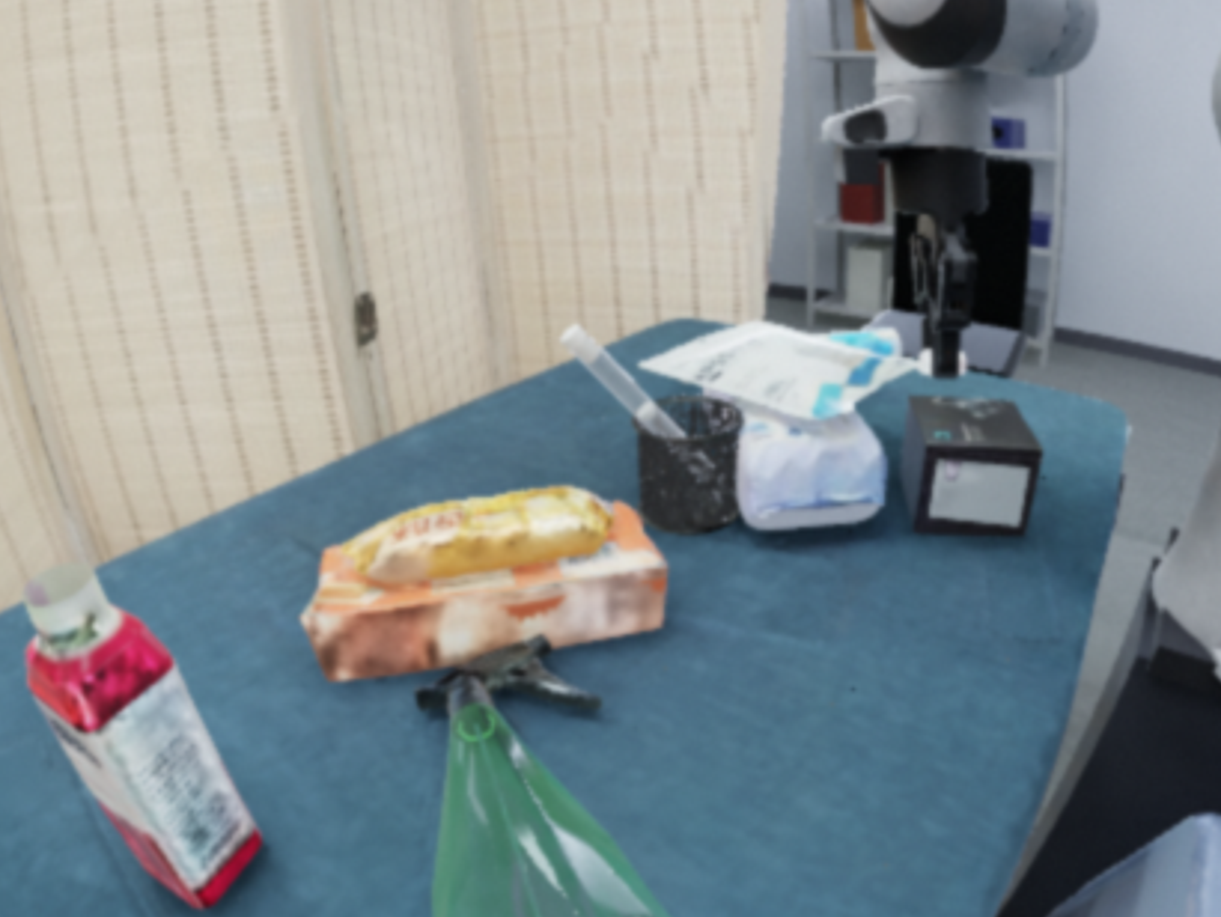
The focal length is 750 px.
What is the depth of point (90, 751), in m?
0.244
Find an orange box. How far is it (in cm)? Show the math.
Position in the image: (343, 599)
Edges: (301, 620), (666, 565)
Size in pixels = √((666 - 301)² + (620 - 565)²) = 369 px
Physical size ≈ 23.1 cm
Distance = focal length × physical size / size in pixels = 750 × 23.1 / 369 = 47.0 cm
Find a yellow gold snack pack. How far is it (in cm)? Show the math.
Position in the image: (492, 546)
Edges: (345, 555), (615, 515)
Size in pixels = √((615 - 345)² + (555 - 515)²) = 273 px
Physical size ≈ 17.8 cm
Distance = focal length × physical size / size in pixels = 750 × 17.8 / 273 = 48.9 cm
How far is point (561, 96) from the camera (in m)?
1.129
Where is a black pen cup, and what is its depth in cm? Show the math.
Position in the image: (665, 504)
Edges: (637, 465), (735, 465)
Size in pixels = 735 - 637 = 98 px
Physical size ≈ 7.8 cm
Distance = focal length × physical size / size in pixels = 750 × 7.8 / 98 = 59.7 cm
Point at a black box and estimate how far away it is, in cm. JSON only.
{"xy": [963, 457], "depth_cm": 50.5}
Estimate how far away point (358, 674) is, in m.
0.457
